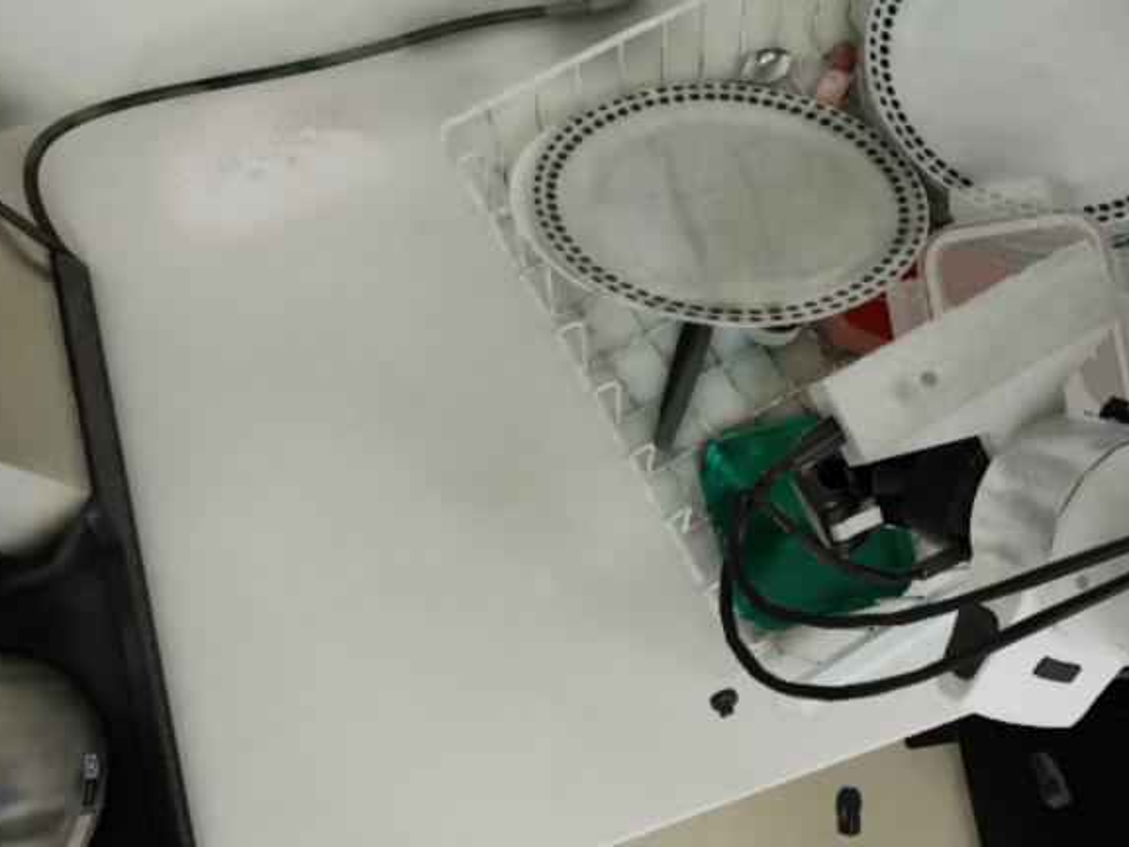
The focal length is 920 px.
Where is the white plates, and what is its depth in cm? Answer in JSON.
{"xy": [808, 191], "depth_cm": 62.8}
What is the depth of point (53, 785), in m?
0.51
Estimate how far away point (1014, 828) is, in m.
1.28
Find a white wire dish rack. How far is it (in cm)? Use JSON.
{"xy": [487, 212], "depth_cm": 57.8}
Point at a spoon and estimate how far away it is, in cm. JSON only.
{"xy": [771, 69], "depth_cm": 71.9}
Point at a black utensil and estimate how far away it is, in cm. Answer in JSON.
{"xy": [685, 367], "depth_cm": 64.5}
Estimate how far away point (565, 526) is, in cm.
62.7
